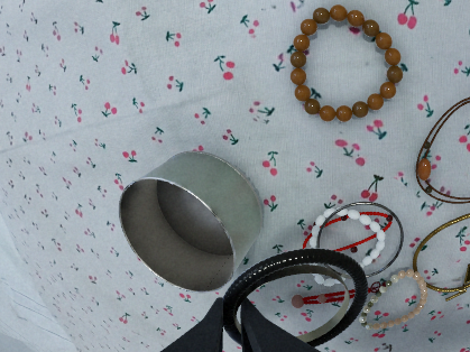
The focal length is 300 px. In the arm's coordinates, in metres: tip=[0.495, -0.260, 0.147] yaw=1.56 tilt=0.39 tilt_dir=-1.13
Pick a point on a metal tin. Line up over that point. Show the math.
Metal tin: pixel (169, 206)
Spot straight below the gripper: (270, 219)
Error right in the picture ≈ -0.090 m
Error up in the picture ≈ -0.008 m (measured in the arm's xy plane; from this camera angle, the point appears above the landing spot)
Picture right, in the arm's axes = (cos(yaw), sin(yaw)) = (cos(1.56), sin(1.56)) = (0.011, 1.000)
Picture up, in the arm's axes = (-sin(yaw), cos(yaw)) = (-1.000, 0.011)
Move = error right × picture right + error up × picture up = -0.090 × (0.011, 1.000) + (-0.008) × (-1.000, 0.011) = (0.007, -0.090) m
New position = tip + move = (0.495, -0.260) + (0.007, -0.090) = (0.502, -0.350) m
Distance to move = √(0.007² + (-0.090)²) = 0.090 m
Already lined up (within 0.02 m)? 0.090 ≥ 0.02, so no
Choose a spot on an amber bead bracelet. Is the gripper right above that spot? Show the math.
Amber bead bracelet: pixel (306, 25)
Spot straight below the gripper: (270, 219)
Error right in the picture ≈ 0.019 m
Error up in the picture ≈ 0.142 m
Picture right, in the arm's axes = (cos(yaw), sin(yaw)) = (cos(1.56), sin(1.56)) = (0.011, 1.000)
Picture up, in the arm's axes = (-sin(yaw), cos(yaw)) = (-1.000, 0.011)
Move = error right × picture right + error up × picture up = 0.019 × (0.011, 1.000) + 0.142 × (-1.000, 0.011) = (-0.142, 0.021) m
New position = tip + move = (0.495, -0.260) + (-0.142, 0.021) = (0.353, -0.239) m
Distance to move = √((-0.142)² + 0.021²) = 0.144 m
Lined up (within 0.02 m)? 0.144 ≥ 0.02, so no
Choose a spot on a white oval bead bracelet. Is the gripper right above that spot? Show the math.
White oval bead bracelet: pixel (357, 214)
Spot straight below the gripper: (270, 219)
Error right in the picture ≈ 0.065 m
Error up in the picture ≈ 0.021 m
Picture right, in the arm's axes = (cos(yaw), sin(yaw)) = (cos(1.56), sin(1.56)) = (0.011, 1.000)
Picture up, in the arm's axes = (-sin(yaw), cos(yaw)) = (-1.000, 0.011)
Move = error right × picture right + error up × picture up = 0.065 × (0.011, 1.000) + 0.021 × (-1.000, 0.011) = (-0.020, 0.065) m
New position = tip + move = (0.495, -0.260) + (-0.020, 0.065) = (0.475, -0.195) m
Distance to move = √((-0.020)² + 0.065²) = 0.068 m
Lined up (within 0.02 m)? 0.068 ≥ 0.02, so no
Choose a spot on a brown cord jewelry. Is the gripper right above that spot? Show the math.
Brown cord jewelry: pixel (425, 169)
Spot straight below the gripper: (270, 219)
Error right in the picture ≈ 0.104 m
Error up in the picture ≈ 0.061 m
Picture right, in the arm's axes = (cos(yaw), sin(yaw)) = (cos(1.56), sin(1.56)) = (0.011, 1.000)
Picture up, in the arm's axes = (-sin(yaw), cos(yaw)) = (-1.000, 0.011)
Move = error right × picture right + error up × picture up = 0.104 × (0.011, 1.000) + 0.061 × (-1.000, 0.011) = (-0.060, 0.105) m
New position = tip + move = (0.495, -0.260) + (-0.060, 0.105) = (0.435, -0.155) m
Distance to move = √((-0.060)² + 0.105²) = 0.121 m
Lined up (within 0.02 m)? 0.121 ≥ 0.02, so no
